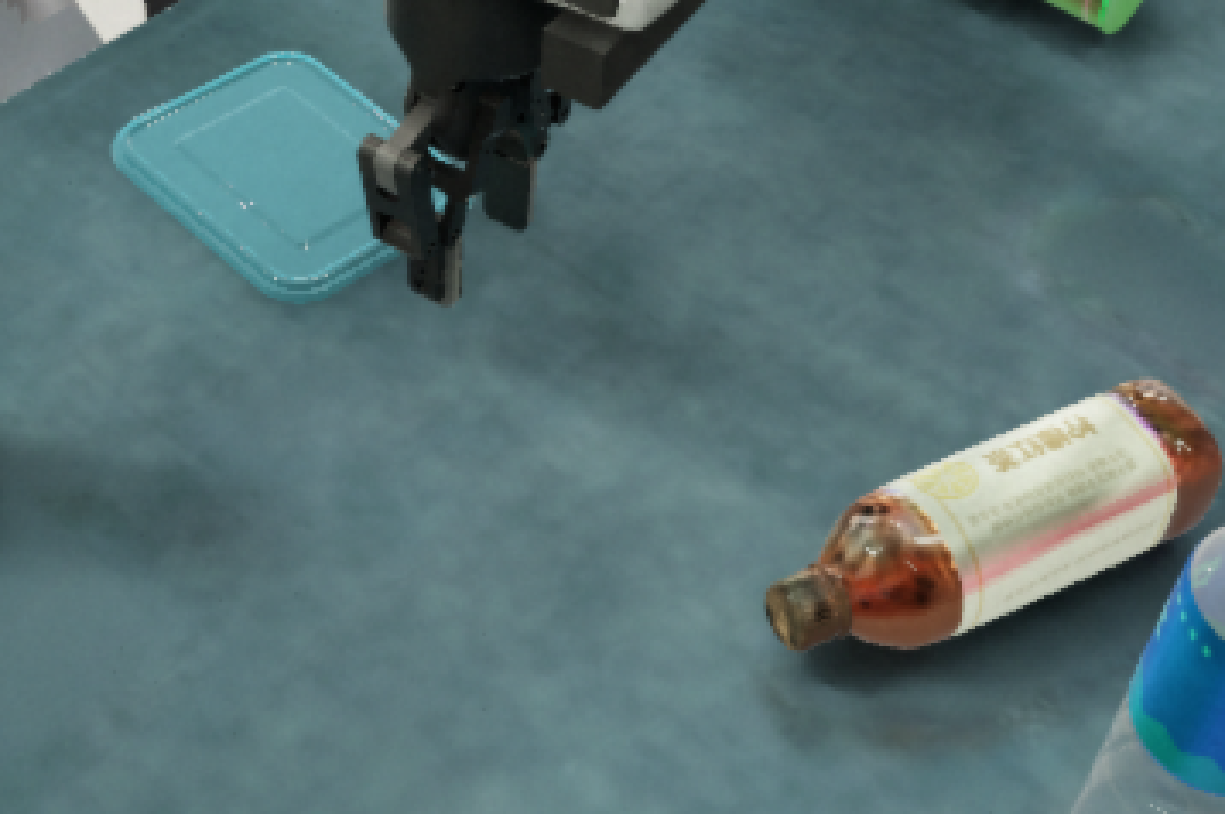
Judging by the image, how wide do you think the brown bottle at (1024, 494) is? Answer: 2.5 in
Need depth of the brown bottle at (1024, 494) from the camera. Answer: 31.6 in
